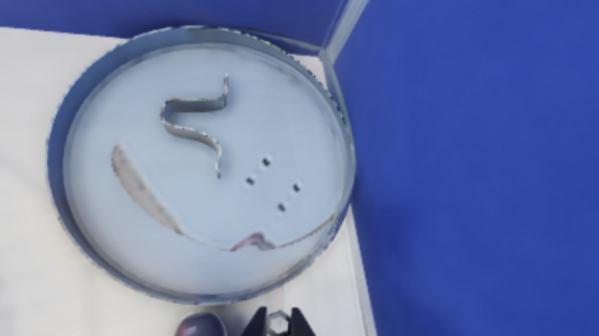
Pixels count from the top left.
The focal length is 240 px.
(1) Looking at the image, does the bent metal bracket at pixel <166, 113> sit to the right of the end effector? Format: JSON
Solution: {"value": false}
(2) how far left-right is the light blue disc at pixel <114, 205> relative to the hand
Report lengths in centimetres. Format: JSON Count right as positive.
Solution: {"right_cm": -10.7}
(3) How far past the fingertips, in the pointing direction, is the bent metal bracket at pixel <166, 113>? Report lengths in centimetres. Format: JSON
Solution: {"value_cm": 9.9}
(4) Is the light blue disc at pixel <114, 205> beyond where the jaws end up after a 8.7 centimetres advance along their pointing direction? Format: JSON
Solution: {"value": false}
